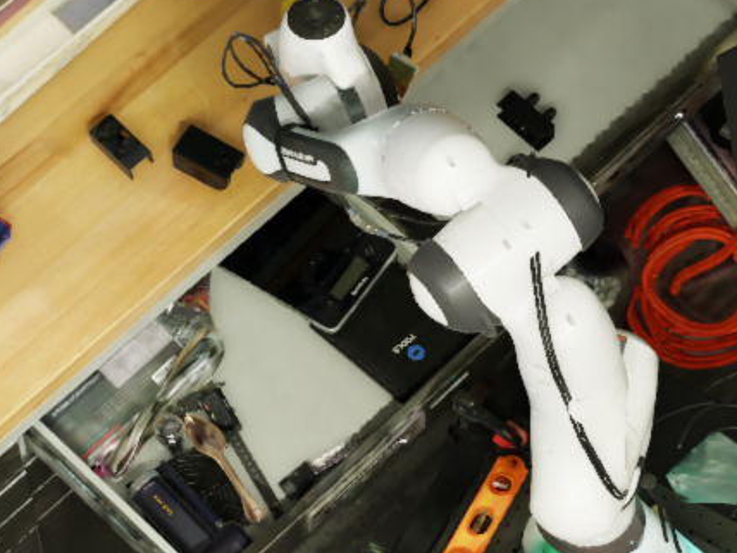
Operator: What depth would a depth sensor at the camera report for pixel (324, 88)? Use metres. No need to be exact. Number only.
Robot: 4.1
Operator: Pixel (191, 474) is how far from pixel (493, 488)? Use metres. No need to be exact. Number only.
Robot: 0.4
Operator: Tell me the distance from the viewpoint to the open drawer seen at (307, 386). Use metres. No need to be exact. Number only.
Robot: 4.5
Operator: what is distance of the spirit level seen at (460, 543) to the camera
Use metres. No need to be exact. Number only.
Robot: 4.4
